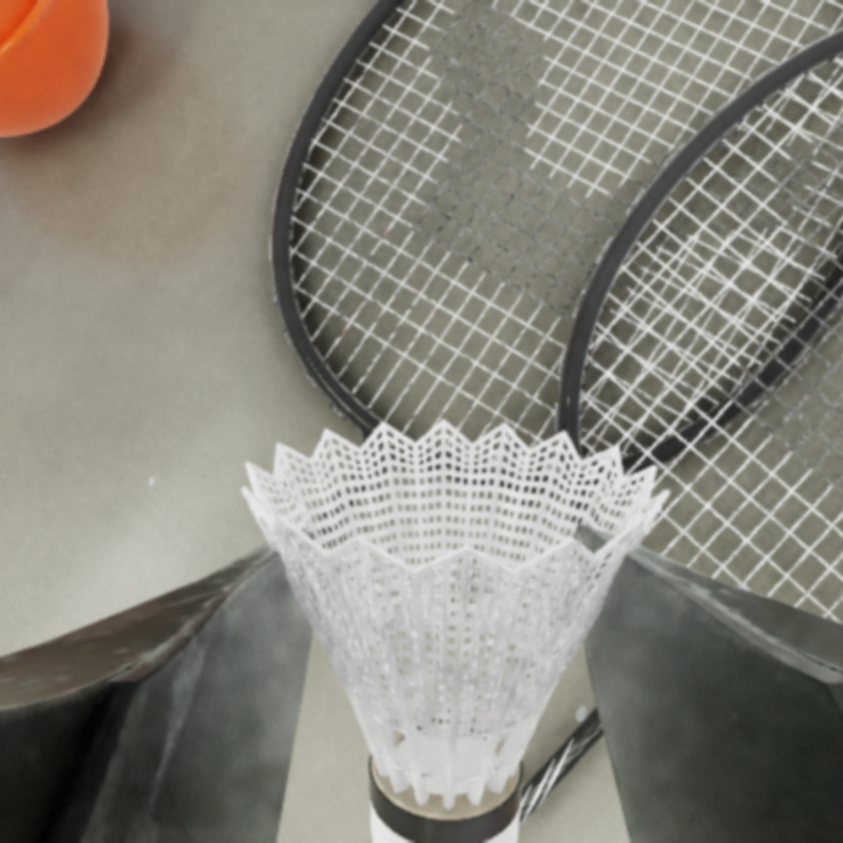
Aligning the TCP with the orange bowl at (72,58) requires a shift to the left.
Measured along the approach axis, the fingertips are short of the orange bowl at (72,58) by 19.8 centimetres.
